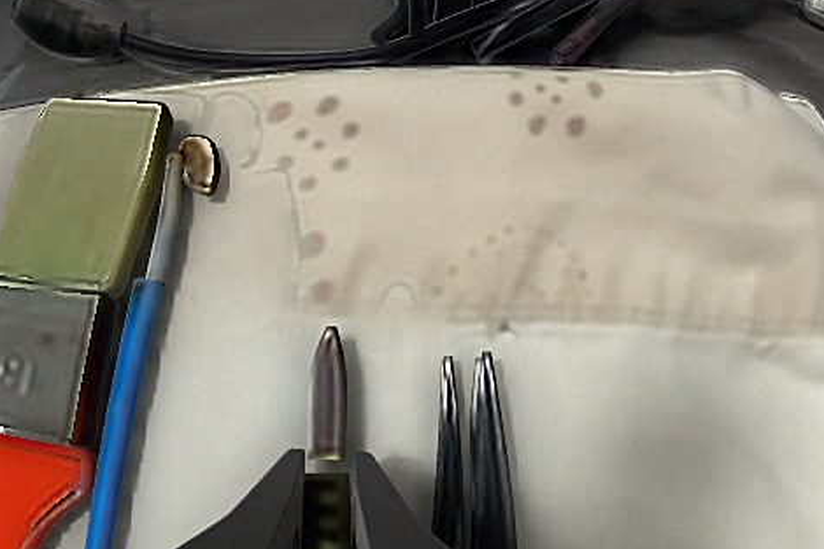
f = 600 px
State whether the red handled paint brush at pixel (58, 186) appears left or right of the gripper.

left

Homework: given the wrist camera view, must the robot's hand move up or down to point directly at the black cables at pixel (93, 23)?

up

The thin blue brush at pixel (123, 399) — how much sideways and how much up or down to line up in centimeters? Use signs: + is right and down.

(-4.3, -0.9)

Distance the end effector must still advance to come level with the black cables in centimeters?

7.3

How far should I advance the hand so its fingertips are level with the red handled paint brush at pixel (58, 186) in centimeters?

3.8

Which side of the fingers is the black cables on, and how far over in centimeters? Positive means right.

-6.8

